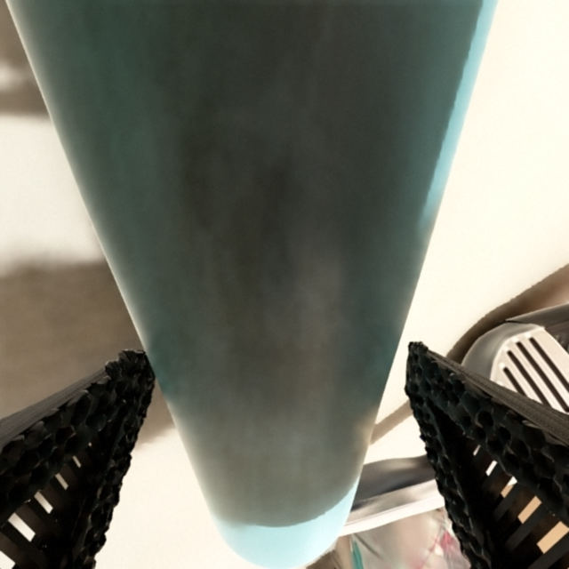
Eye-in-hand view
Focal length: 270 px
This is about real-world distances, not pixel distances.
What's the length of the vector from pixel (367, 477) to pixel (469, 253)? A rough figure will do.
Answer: ~20 cm
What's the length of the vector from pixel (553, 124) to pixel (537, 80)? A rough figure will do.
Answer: ~4 cm
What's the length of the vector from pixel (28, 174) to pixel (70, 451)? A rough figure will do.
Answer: ~7 cm
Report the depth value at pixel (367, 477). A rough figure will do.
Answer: Somewhere near 23 cm.
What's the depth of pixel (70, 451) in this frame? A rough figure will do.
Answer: Depth: 6 cm.
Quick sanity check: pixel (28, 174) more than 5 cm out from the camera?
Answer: yep
